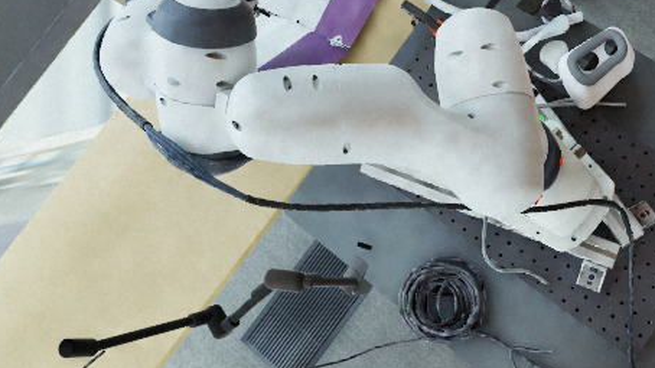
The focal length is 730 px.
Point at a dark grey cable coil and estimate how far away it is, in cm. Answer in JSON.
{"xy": [473, 309], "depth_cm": 120.4}
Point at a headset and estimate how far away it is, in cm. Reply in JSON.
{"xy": [598, 62], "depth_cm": 119.6}
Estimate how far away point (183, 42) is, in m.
0.751
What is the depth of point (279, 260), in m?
2.230
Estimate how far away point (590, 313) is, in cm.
117.7
